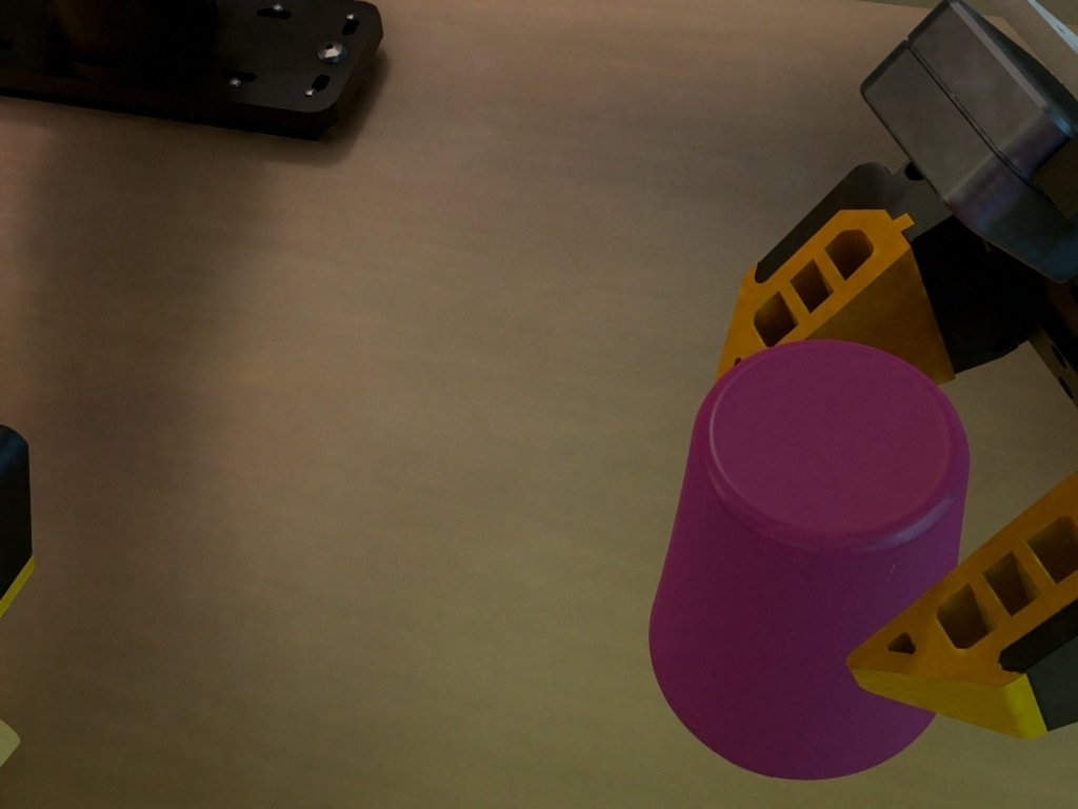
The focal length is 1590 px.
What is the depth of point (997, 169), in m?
0.266
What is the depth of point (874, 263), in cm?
34.6
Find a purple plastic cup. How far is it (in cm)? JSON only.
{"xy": [854, 449], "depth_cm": 32.3}
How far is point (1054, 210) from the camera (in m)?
0.273
